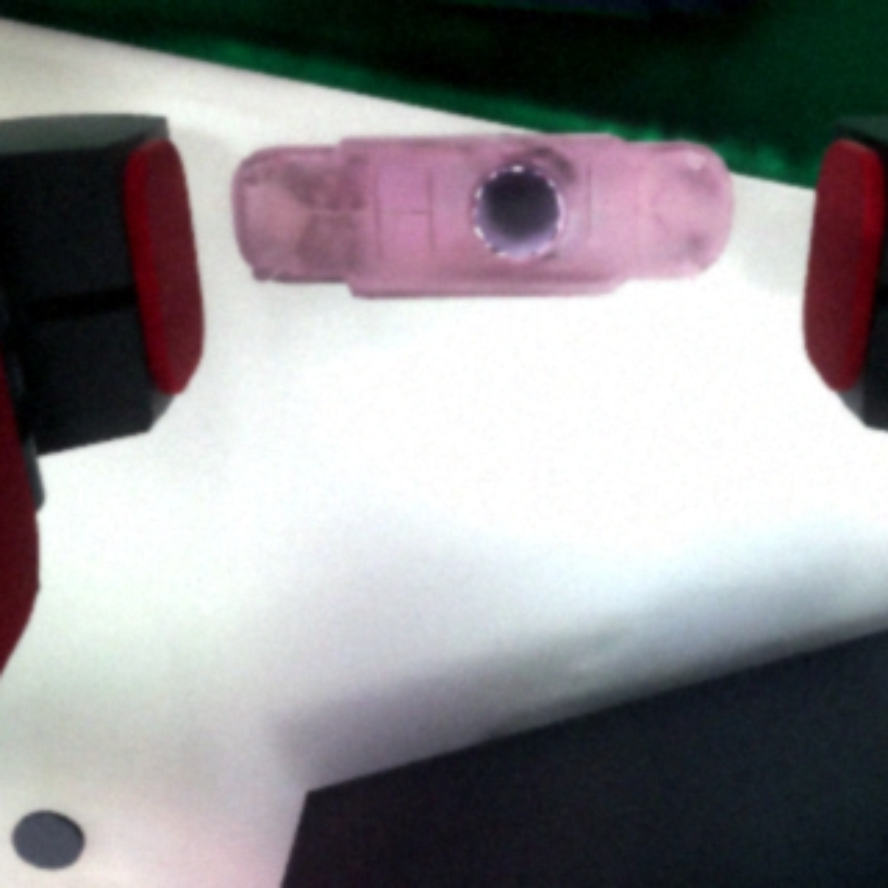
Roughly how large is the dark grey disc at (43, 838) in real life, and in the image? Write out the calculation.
Real span ~ 1.6 cm
Edges: (16, 825), (80, 856)
Span in the image = sqrt((80 - 16)**2 + (856 - 825)**2) = 71 px
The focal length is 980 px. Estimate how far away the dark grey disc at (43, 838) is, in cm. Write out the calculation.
Distance = focal length * real span / span in the image = 980 * 1.6 / 71 = 22.1 cm
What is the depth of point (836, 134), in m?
0.153
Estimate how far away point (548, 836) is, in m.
0.183
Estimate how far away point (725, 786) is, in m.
0.181
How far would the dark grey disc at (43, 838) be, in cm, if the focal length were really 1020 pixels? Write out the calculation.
Distance = focal length * real span / span in the image = 1020 * 1.6 / 71 = 23.0 cm
